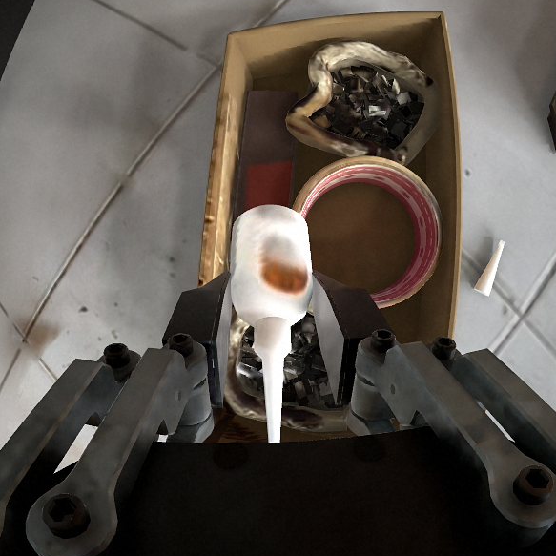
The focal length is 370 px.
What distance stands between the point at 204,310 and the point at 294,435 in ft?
0.495

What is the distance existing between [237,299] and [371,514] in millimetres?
90

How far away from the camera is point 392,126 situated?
22.0 cm

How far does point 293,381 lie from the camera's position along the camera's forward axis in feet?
0.771

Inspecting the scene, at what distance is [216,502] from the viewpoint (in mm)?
40

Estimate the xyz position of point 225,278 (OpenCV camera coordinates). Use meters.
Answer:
(-0.017, 0.000, 0.121)

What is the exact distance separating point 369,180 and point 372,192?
0.034ft

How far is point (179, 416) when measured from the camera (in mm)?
61

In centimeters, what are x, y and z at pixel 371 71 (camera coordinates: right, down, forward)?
(6.4, -13.7, 21.5)

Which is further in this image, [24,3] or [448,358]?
[24,3]

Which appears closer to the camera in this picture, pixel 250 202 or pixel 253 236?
pixel 253 236

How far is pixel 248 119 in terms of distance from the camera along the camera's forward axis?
224 mm

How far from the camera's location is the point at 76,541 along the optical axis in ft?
0.087

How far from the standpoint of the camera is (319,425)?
203 millimetres

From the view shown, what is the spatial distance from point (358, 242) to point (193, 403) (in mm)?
190

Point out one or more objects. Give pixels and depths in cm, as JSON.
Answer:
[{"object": "white cone cap", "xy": [491, 270], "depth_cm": 22.8}, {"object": "white glue bottle", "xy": [257, 246], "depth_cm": 12.4}, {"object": "long frame moulding", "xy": [553, 118], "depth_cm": 21.4}, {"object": "tape roll", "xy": [349, 170], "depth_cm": 20.3}]

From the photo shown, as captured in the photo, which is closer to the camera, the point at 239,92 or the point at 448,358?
the point at 448,358

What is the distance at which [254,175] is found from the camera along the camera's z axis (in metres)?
0.224
